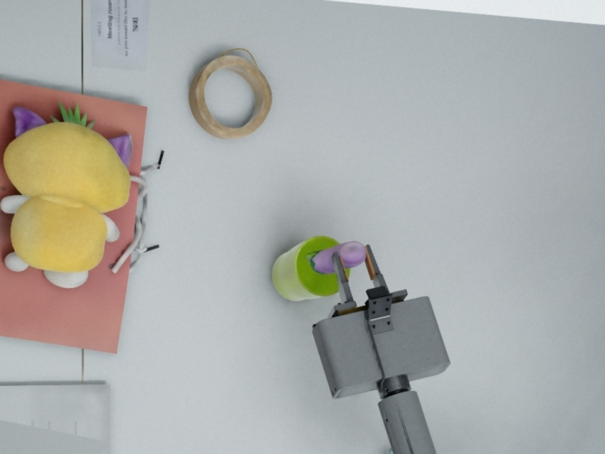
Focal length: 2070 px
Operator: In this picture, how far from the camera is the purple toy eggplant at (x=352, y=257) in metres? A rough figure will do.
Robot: 2.4 m
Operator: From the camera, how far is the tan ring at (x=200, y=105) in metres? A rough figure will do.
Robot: 2.5 m
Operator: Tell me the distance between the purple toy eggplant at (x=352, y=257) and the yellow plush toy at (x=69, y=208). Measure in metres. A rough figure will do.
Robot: 0.3 m
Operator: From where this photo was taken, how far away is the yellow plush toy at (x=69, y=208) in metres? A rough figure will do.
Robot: 2.3 m
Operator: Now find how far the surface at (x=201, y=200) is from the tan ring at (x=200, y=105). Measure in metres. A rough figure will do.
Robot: 0.1 m
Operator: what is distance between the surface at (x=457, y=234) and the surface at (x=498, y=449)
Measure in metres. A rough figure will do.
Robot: 0.3 m
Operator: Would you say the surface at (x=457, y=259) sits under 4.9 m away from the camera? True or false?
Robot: true
